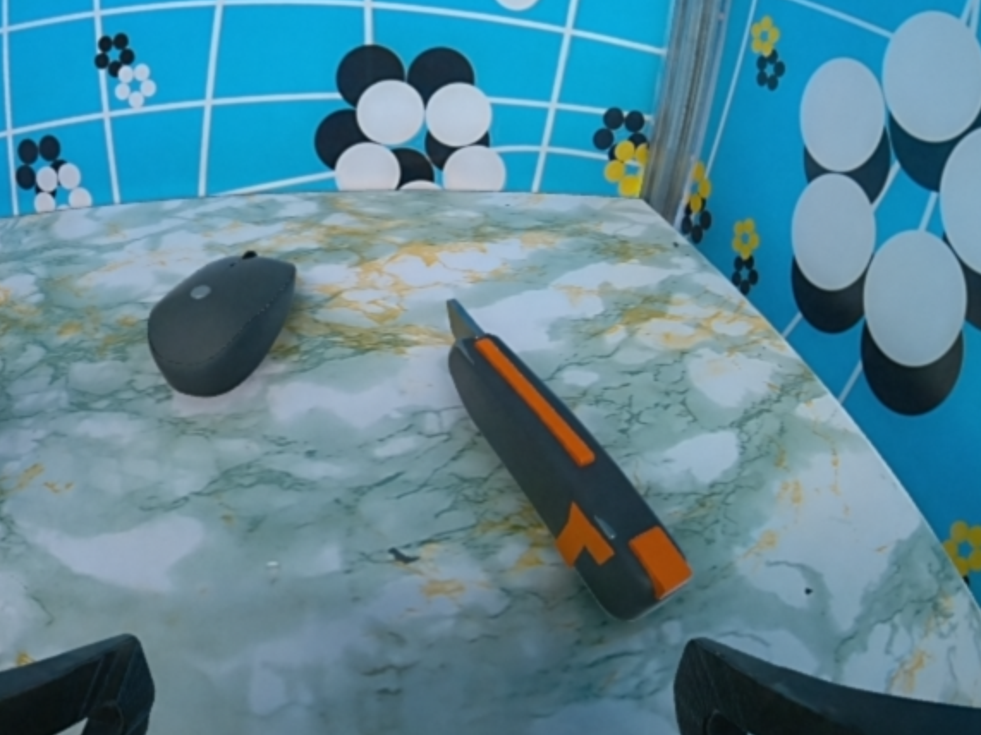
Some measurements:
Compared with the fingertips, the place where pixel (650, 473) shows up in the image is higher.
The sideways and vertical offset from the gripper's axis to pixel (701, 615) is 3.5 inches to the right and 1.5 inches down.
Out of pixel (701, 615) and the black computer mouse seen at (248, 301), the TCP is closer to pixel (701, 615).
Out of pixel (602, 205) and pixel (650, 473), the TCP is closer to pixel (650, 473).
